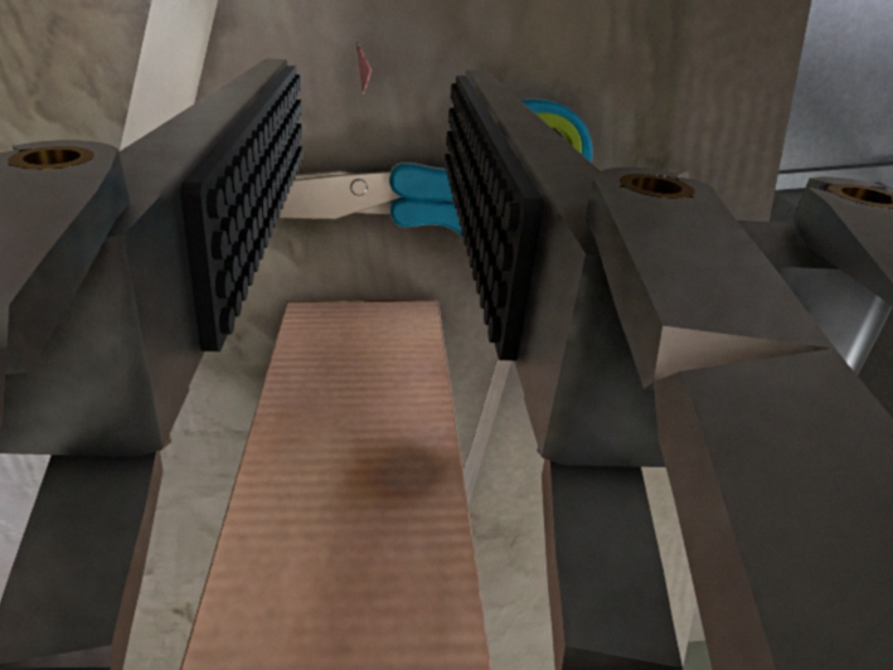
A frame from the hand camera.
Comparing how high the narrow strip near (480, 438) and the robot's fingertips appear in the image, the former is lower.
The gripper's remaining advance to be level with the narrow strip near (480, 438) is 60 mm.
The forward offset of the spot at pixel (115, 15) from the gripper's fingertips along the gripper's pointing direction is 64 mm.
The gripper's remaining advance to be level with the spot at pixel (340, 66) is 64 mm.
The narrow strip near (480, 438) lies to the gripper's right.
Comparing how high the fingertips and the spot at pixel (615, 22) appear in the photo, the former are lower.
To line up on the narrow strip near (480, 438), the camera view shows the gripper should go down.
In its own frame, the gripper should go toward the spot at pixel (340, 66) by 11 mm to the left and 1 mm up.
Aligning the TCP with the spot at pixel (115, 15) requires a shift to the left.
